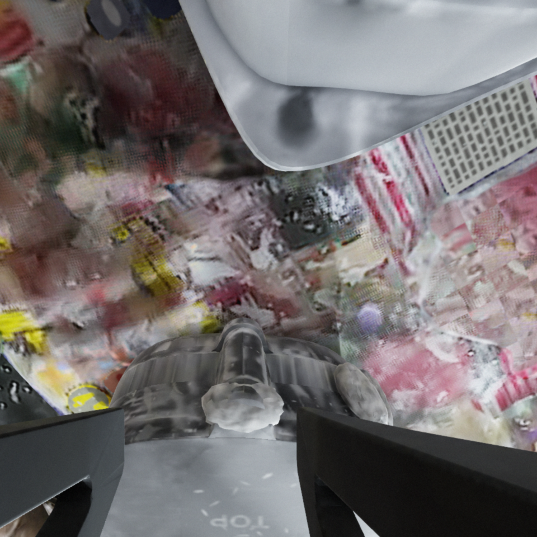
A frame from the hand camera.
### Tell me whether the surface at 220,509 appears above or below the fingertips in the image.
below

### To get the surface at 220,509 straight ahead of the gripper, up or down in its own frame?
down

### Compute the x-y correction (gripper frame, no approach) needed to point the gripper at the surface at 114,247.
left: 2.0 inches and up: 1.9 inches

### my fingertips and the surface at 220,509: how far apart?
roughly 2.1 inches

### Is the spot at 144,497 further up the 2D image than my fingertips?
no

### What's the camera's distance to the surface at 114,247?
roughly 5.2 inches

